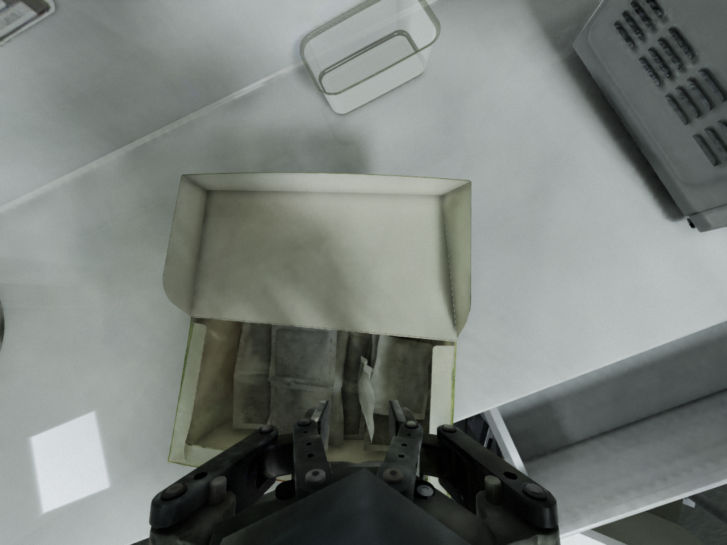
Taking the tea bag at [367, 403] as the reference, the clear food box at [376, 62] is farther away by 0.168 m.
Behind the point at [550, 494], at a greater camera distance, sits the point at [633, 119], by 0.225 m.
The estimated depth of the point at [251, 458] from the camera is 0.112 m.
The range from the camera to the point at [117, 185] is 0.427 m.
